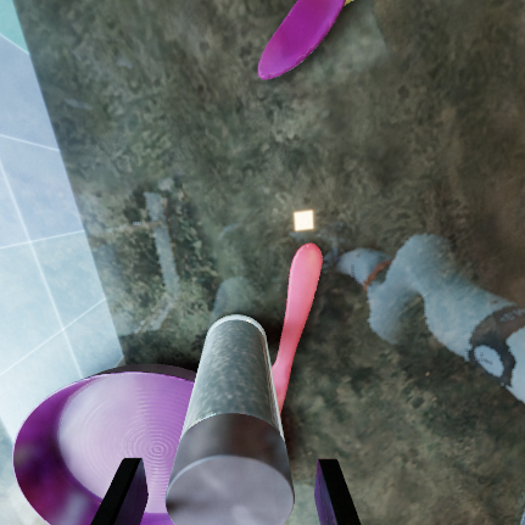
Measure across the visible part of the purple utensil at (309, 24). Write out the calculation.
Real span ~ 2.0 cm
Edge pixels: (288, 13), (326, 34)
Span in the image = sqrt((326 - 288)**2 + (34 - 13)**2) = 43 px
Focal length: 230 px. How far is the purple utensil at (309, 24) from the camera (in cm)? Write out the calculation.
Distance from the camera = focal length * real span / span in the image = 230 * 2.0 / 43 = 10.7 cm
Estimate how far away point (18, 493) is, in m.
0.20
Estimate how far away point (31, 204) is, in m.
0.14
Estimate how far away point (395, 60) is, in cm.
12.2
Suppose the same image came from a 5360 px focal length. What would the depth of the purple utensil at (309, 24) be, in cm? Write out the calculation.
Distance from the camera = focal length * real span / span in the image = 5360 * 2.0 / 43 = 249.3 cm
